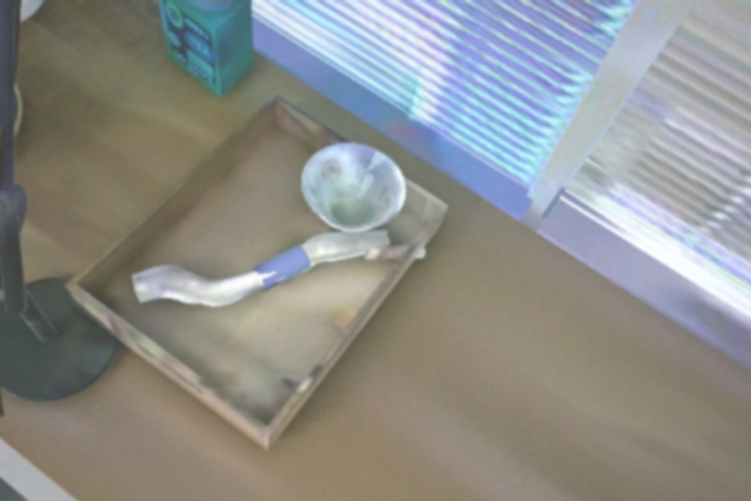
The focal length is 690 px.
Before I do anything, I need to know how wide the patterned bowl at pixel (371, 181) is.
Approximately 13.5 centimeters.
What distance is the patterned bowl at pixel (371, 181) from the camera at?
Approximately 93.2 centimeters.
